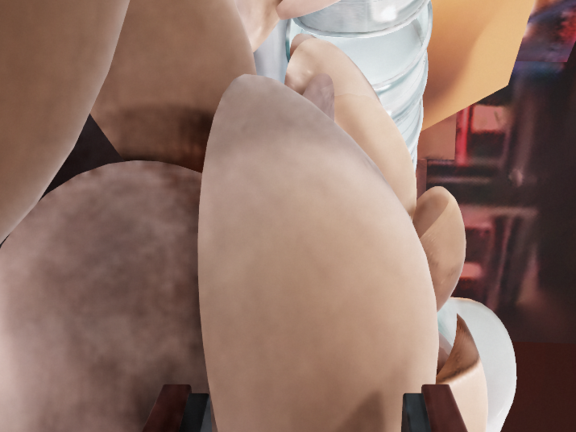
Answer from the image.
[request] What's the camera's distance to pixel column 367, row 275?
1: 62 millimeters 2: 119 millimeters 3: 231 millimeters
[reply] 2
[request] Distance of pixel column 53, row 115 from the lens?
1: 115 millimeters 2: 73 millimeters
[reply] 2
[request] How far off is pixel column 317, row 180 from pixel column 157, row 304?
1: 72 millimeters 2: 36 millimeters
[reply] 2
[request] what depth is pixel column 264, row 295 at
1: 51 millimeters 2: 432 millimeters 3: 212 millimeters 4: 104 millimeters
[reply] 4
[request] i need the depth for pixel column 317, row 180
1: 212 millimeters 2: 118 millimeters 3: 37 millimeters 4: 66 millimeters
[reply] 2
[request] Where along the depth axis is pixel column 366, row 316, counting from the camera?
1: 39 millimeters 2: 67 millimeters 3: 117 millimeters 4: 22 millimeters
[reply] 3
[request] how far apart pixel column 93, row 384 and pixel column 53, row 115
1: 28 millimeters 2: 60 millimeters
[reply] 2
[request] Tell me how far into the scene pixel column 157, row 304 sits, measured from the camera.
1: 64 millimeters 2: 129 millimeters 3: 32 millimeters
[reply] 2
